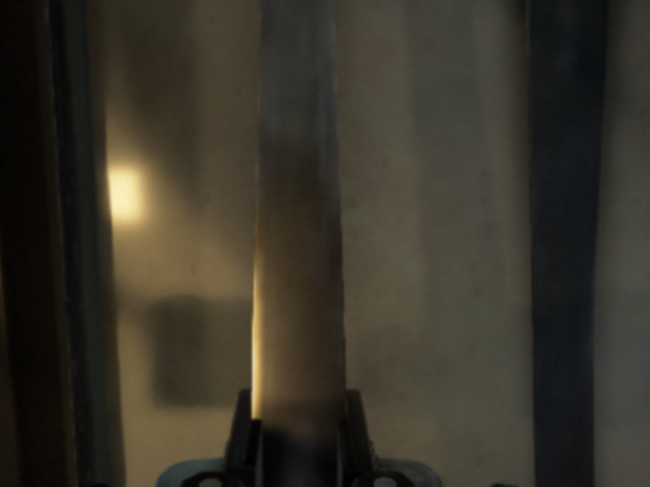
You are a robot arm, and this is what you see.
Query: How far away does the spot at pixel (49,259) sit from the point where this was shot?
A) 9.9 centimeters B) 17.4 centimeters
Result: B
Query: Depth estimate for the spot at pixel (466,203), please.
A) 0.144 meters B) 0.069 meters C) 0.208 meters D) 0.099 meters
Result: C
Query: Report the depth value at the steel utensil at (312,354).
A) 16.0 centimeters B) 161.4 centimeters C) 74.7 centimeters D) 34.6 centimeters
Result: A
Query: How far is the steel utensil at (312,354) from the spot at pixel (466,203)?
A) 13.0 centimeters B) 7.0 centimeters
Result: B
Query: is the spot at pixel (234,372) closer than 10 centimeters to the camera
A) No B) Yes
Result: A
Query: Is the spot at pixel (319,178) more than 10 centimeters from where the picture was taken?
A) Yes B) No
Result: A
